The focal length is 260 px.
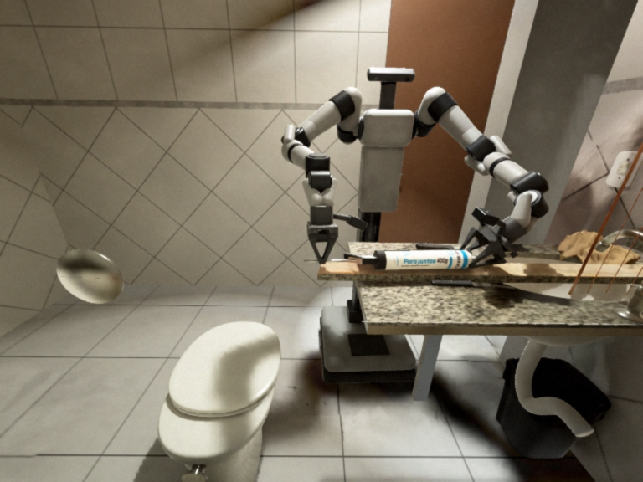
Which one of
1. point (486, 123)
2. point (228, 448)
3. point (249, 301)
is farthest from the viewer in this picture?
point (249, 301)

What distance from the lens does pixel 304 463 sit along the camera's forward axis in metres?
1.05

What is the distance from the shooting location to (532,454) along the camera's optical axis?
3.503 feet

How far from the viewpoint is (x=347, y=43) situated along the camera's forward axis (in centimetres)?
160.0

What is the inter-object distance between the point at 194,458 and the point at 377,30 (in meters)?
2.20

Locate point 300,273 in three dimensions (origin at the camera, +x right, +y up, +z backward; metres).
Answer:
(-0.177, -0.278, -2.221)

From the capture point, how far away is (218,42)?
1595mm

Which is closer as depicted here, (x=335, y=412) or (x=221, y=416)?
(x=221, y=416)

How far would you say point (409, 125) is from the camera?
996mm

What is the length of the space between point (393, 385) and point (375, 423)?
238mm

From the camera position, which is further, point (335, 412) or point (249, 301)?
point (249, 301)

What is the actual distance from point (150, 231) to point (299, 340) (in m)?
1.48

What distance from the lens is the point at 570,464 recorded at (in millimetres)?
1062

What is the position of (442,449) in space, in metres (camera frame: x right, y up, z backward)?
(0.520, -0.897, -1.107)

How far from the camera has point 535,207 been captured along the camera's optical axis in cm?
60.1

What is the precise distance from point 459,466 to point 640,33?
1727 millimetres

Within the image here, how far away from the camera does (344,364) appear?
128.6 cm

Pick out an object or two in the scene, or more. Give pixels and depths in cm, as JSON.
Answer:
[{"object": "toilet cover", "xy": [243, 363], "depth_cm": 99.4}, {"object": "black handled knife", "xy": [444, 282], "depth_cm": 63.8}]
